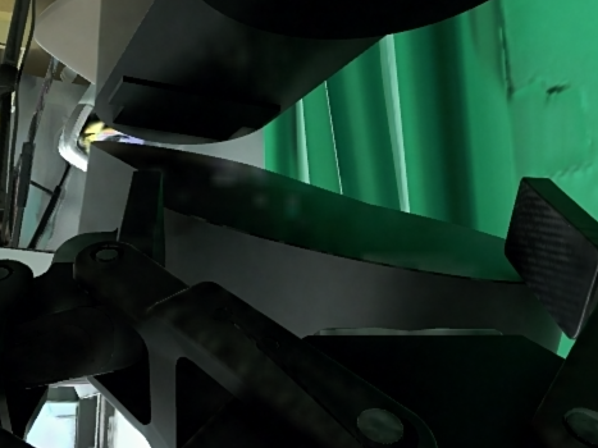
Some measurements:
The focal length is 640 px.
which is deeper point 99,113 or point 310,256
point 99,113
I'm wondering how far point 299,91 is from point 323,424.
0.282 m
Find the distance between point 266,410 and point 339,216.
0.138 m
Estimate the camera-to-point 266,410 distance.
0.080 m
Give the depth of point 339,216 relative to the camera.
0.215 m
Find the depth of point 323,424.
0.075 m
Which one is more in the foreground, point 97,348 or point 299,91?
point 97,348
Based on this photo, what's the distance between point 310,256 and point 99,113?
0.251 m
